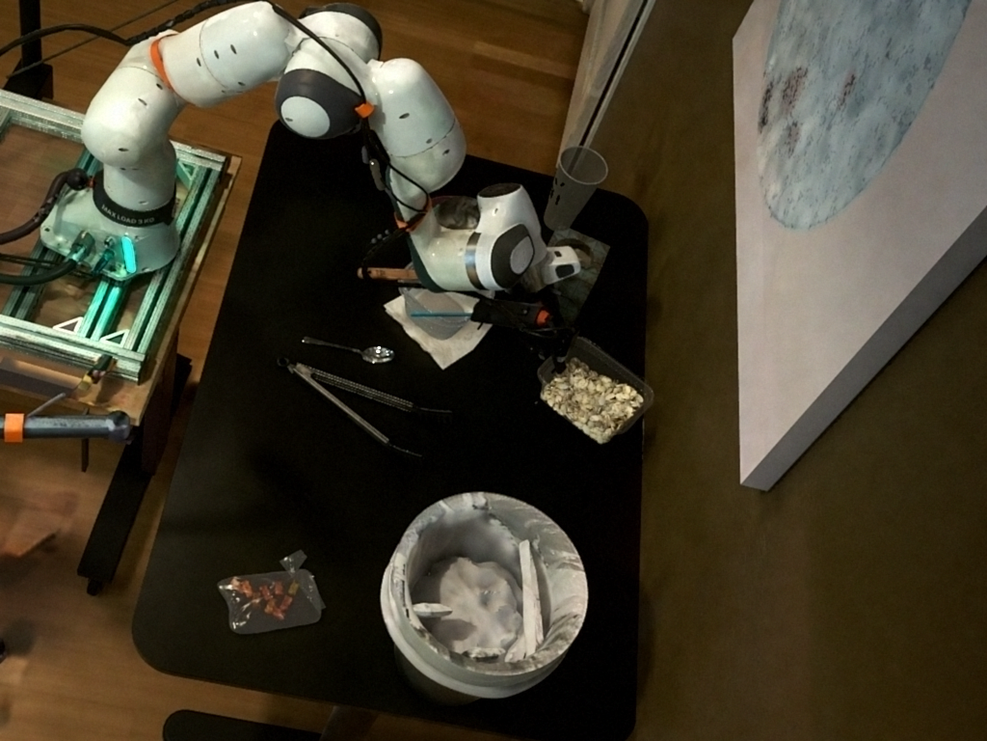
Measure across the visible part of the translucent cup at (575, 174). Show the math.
Real size: about 17.9 cm
Edge pixels: (543, 220), (594, 150)
Size in pixels = sqrt((594 - 543)^2 + (220 - 150)^2) = 87 px
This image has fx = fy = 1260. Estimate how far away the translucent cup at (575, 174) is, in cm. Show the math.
Distance from the camera = focal length * real size / size in pixels = 1260 * 17.9 / 87 = 259.2 cm
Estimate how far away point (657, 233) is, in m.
2.551
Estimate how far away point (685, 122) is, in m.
2.536
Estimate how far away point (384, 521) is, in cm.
208.5
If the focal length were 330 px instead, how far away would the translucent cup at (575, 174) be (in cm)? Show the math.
Distance from the camera = focal length * real size / size in pixels = 330 * 17.9 / 87 = 67.9 cm
